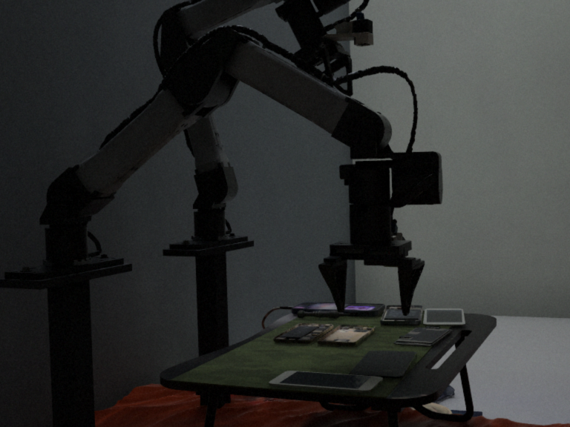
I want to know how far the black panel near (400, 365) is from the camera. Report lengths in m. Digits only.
1.14
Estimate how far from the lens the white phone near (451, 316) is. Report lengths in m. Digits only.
1.49
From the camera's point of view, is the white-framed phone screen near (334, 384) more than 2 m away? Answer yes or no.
no
